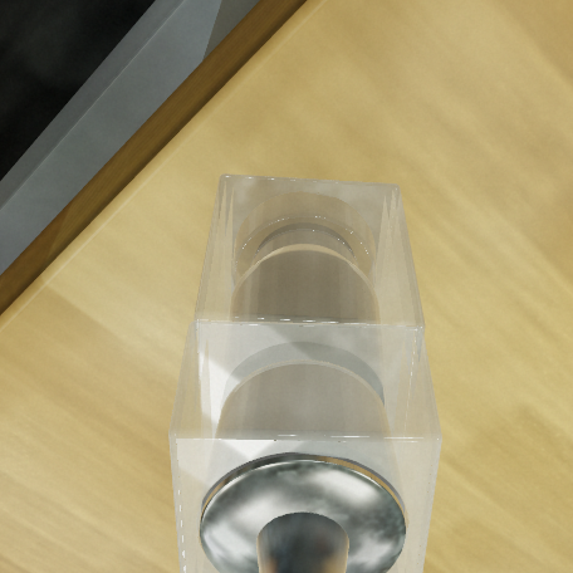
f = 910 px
The surface at 103,297 further away than the surface at 55,39?
Answer:
No.
Depth estimate for the surface at 549,549, please. In cm, please.
Answer:
24.6 centimeters.
Camera distance of the surface at 481,117 in cm?
Answer:
17.9 centimeters.
How much distance lies between the surface at 566,150 and the surface at 103,297, point to point in cm?
Answer:
10.3 centimeters.
